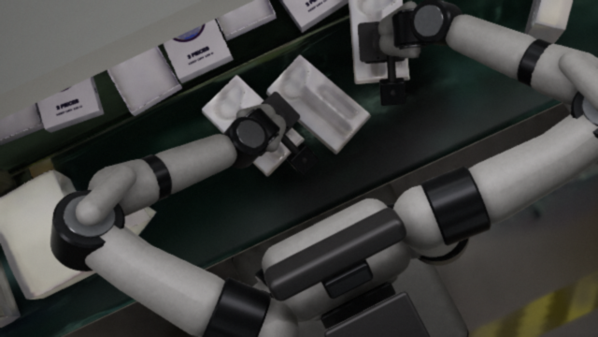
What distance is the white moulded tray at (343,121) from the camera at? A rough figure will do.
1.4m
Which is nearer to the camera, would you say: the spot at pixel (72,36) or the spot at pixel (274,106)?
The spot at pixel (72,36)
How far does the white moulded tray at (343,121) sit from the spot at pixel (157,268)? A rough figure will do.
0.6m
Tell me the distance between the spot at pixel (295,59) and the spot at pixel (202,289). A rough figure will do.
0.6m
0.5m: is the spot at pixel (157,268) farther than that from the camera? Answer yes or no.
Yes
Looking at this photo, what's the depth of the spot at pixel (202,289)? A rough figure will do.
0.9m
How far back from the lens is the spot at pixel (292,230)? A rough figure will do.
1.9m
